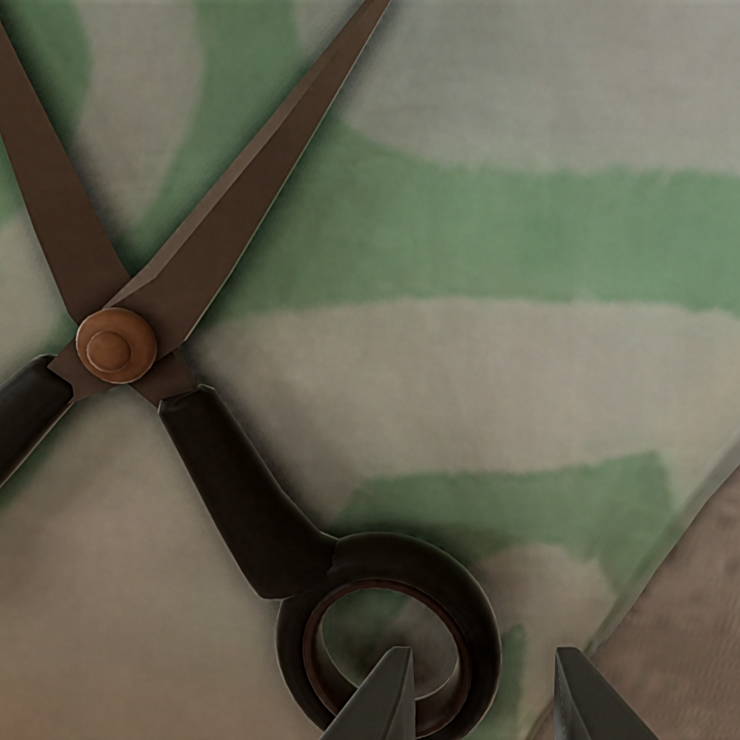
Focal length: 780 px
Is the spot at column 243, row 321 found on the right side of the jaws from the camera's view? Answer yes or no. no
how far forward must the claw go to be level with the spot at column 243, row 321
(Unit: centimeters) 1.2 cm
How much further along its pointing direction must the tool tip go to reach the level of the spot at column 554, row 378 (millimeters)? 12 mm
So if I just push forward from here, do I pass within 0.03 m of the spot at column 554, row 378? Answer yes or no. no
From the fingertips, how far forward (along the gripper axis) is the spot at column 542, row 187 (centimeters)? 1.2 cm
